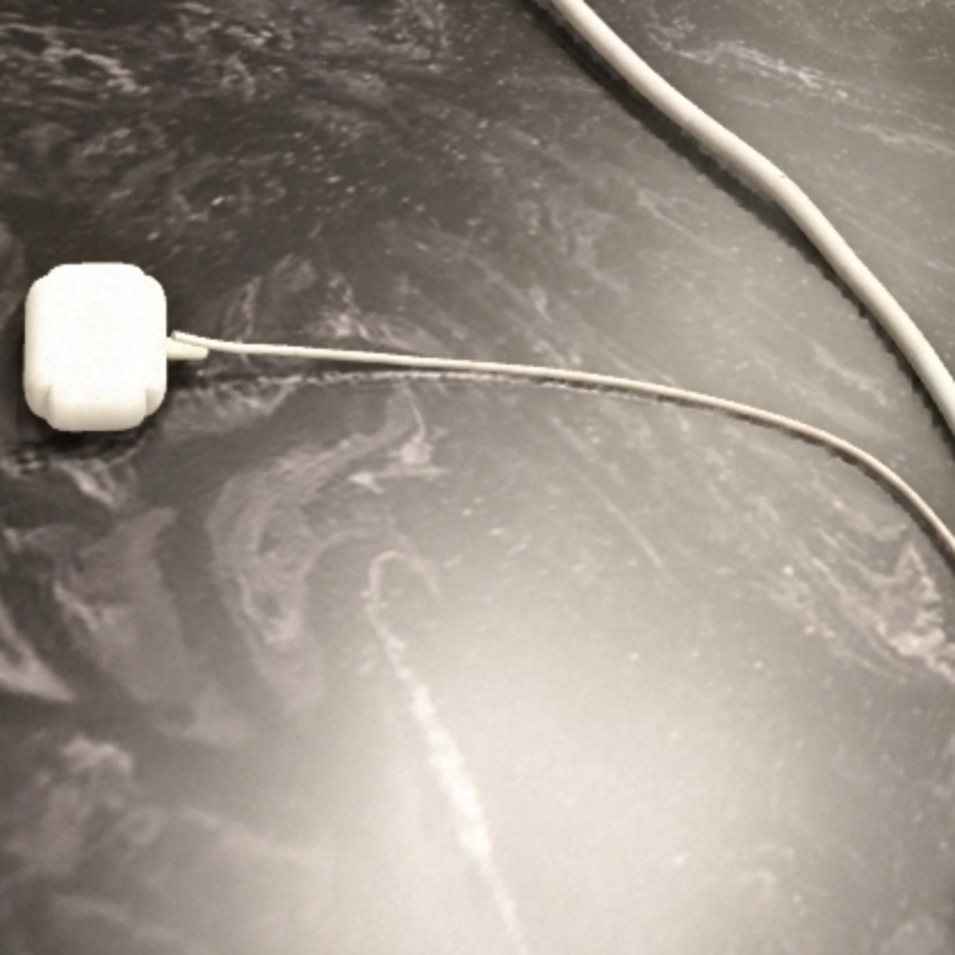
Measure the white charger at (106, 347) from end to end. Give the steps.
Physical span ≈ 5.5 cm
Edges: (25, 347), (202, 347)
Span in the image = 202 - 25 = 177 px
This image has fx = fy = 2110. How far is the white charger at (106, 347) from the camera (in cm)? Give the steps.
Distance = focal length * physical span / span in the image = 2110 * 5.5 / 177 = 65.6 cm
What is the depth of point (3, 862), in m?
0.556
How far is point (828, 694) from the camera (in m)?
0.610
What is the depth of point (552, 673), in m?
0.607
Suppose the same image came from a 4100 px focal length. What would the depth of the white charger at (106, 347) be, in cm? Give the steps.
Distance = focal length * physical span / span in the image = 4100 * 5.5 / 177 = 127.4 cm
